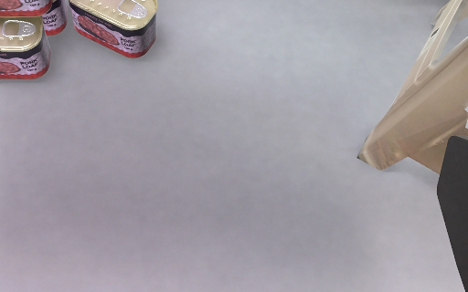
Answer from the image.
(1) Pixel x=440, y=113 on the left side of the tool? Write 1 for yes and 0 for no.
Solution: 0
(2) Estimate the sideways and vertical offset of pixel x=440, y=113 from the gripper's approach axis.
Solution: The alignment correction needed for pixel x=440, y=113 in the gripper frame is 20.3 cm to the right and 17.3 cm down.
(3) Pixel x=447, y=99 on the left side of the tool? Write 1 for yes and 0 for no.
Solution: 0
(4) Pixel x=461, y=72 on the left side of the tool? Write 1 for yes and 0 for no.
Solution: 0
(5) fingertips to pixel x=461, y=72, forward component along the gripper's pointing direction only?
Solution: To be level with pixel x=461, y=72, the gripper must still advance 33.8 cm.
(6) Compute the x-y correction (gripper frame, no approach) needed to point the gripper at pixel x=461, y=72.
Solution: In the tool frame, pointing the fingers straight at pixel x=461, y=72 calls for a shift of 20.6 cm to the right and 12.3 cm down.
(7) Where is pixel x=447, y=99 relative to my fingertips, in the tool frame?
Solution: In the gripper frame, the offset from the fingertips to pixel x=447, y=99 is 20.4 cm to the right, 15.5 cm down and 34.9 cm forward.
